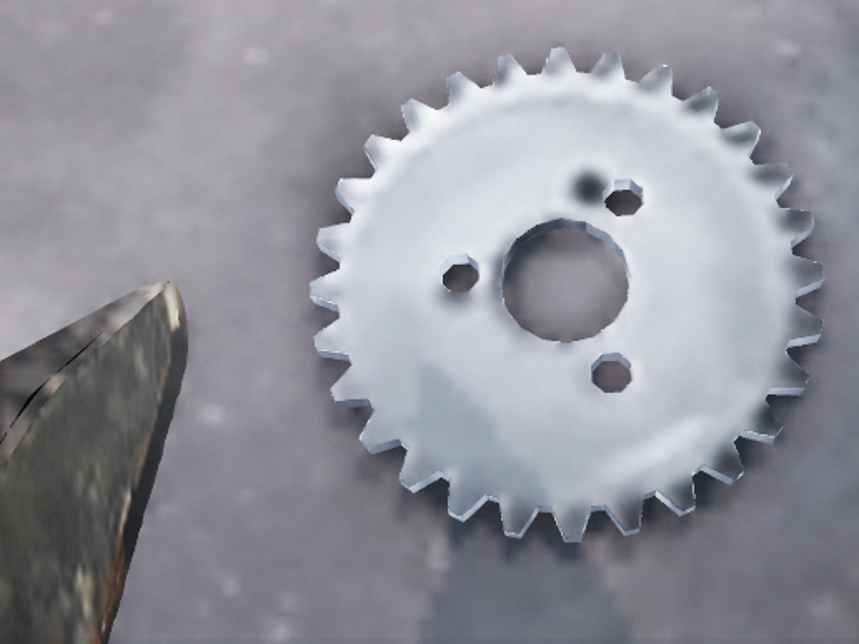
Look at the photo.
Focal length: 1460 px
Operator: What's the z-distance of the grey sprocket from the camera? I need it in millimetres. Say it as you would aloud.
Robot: One hundred seventy-seven millimetres.
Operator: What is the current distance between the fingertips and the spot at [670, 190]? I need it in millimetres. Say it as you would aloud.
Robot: Forty-nine millimetres.
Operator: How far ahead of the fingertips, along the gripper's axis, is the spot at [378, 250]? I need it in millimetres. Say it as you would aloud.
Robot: Forty-three millimetres.
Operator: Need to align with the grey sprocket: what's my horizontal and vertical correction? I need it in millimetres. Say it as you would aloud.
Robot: Thirteen millimetres right, twenty-one millimetres down.
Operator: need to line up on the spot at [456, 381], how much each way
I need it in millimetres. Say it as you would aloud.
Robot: Sixteen millimetres left, twenty-nine millimetres down.
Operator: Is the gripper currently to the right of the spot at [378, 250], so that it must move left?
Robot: Yes.
